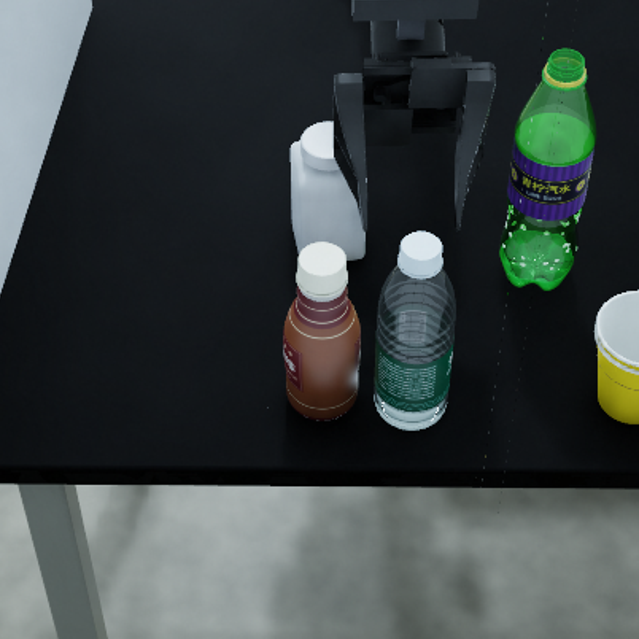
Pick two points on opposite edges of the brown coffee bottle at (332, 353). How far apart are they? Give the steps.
Physical span ≈ 5.9 cm
Edges: (282, 353), (360, 353)
Apparent span = 360 − 282 = 78 px
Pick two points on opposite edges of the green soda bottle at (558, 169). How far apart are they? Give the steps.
Physical span ≈ 6.1 cm
Edges: (510, 163), (589, 174)
Apparent span = √((589 − 510)² + (174 − 163)²) = 80 px
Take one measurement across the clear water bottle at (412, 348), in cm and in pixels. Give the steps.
Physical span ≈ 5.8 cm
Edges: (375, 346), (453, 351)
Apparent span = √((453 − 375)² + (351 − 346)²) = 78 px
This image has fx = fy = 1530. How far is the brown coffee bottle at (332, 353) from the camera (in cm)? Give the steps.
Distance from the camera = focal length × physical span / apparent span = 1530 × 5.9 / 78 = 115.7 cm
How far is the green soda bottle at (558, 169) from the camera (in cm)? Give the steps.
Distance from the camera = focal length × physical span / apparent span = 1530 × 6.1 / 80 = 116.7 cm
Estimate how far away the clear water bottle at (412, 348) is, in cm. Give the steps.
Distance from the camera = focal length × physical span / apparent span = 1530 × 5.8 / 78 = 113.8 cm
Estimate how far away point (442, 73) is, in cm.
113.5
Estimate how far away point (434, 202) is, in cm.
137.5
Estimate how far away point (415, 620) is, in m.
1.926
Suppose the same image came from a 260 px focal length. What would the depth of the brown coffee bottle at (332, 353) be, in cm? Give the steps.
Distance from the camera = focal length × physical span / apparent span = 260 × 5.9 / 78 = 19.7 cm
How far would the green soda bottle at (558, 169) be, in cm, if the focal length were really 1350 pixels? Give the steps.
Distance from the camera = focal length × physical span / apparent span = 1350 × 6.1 / 80 = 102.9 cm
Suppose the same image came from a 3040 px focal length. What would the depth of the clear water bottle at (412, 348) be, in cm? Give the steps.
Distance from the camera = focal length × physical span / apparent span = 3040 × 5.8 / 78 = 226.1 cm
